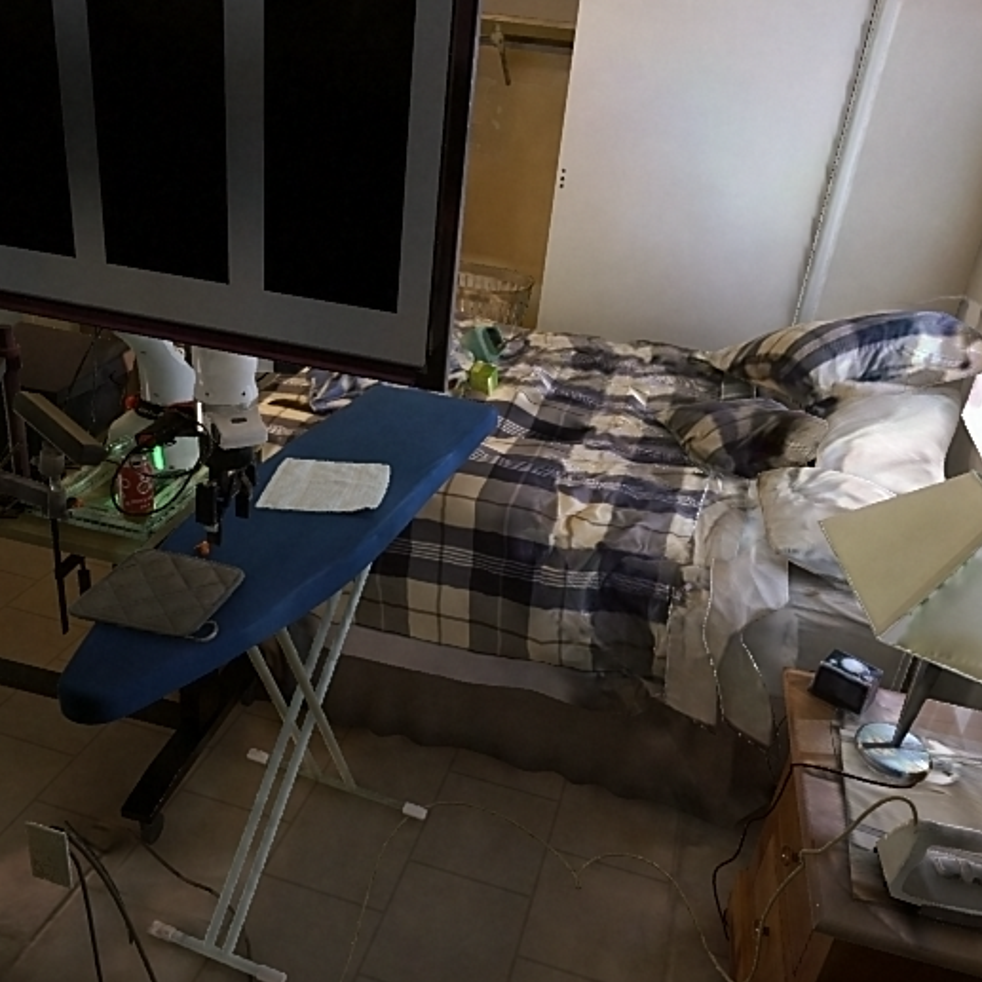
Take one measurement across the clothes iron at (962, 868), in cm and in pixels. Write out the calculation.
True size ≈ 14.7 cm
Edge pixels: (952, 926), (970, 828)
Size in the image = √((970 - 952)² + (926 - 828)²) = 100 px
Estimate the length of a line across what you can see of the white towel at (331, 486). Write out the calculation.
True size ≈ 23.3 cm
Edge pixels: (268, 482), (385, 490)
Size in the image = √((385 - 268)² + (490 - 482)²) = 117 px
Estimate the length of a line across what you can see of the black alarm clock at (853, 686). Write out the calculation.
True size ≈ 11.9 cm
Edge pixels: (816, 668), (875, 697)
Size in the image = √((875 - 816)² + (697 - 668)²) = 66 px
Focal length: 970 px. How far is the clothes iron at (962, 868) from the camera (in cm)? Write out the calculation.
Distance = focal length × true size / size in the image = 970 × 14.7 / 100 = 142.6 cm
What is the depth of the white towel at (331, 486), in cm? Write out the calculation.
Distance = focal length × true size / size in the image = 970 × 23.3 / 117 = 193.2 cm
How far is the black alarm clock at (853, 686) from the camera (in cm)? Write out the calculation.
Distance = focal length × true size / size in the image = 970 × 11.9 / 66 = 174.9 cm
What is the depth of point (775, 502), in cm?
231.1
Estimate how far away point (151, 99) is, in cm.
94.1
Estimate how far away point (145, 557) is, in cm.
161.4
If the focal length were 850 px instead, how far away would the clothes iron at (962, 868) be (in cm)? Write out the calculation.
Distance = focal length × true size / size in the image = 850 × 14.7 / 100 = 125.0 cm
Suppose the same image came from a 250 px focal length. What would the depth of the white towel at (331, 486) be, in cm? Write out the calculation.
Distance = focal length × true size / size in the image = 250 × 23.3 / 117 = 49.8 cm
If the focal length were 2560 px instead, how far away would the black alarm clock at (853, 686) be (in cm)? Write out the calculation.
Distance = focal length × true size / size in the image = 2560 × 11.9 / 66 = 461.6 cm
